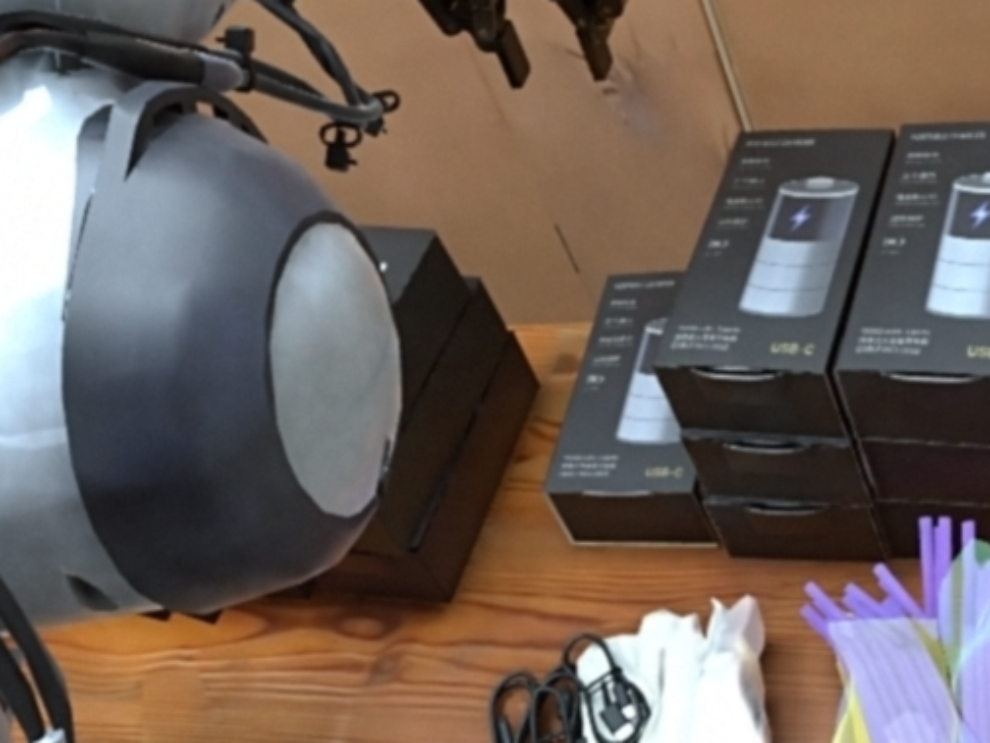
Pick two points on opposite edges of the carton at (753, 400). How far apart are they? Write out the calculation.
Real size ~ 9.6 cm
Edges: (667, 395), (834, 405)
Size in the image = sqrt((834 - 667)**2 + (405 - 395)**2) = 167 px
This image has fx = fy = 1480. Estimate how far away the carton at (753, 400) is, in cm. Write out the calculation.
Distance = focal length * real size / size in the image = 1480 * 9.6 / 167 = 85.1 cm
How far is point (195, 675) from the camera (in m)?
0.97
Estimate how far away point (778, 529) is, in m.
0.88
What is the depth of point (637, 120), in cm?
146.6
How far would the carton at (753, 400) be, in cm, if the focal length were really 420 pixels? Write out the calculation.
Distance = focal length * real size / size in the image = 420 * 9.6 / 167 = 24.1 cm
